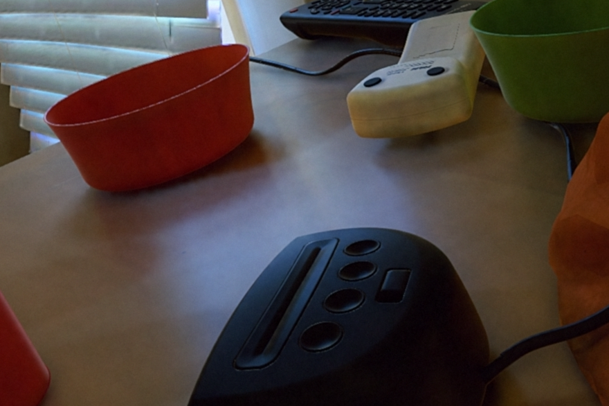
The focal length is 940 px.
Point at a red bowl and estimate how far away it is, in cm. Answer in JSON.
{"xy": [140, 127], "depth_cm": 48.7}
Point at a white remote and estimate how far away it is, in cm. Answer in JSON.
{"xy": [424, 100], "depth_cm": 45.1}
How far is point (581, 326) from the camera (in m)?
0.260
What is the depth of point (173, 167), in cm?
50.2
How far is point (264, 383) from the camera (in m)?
0.229
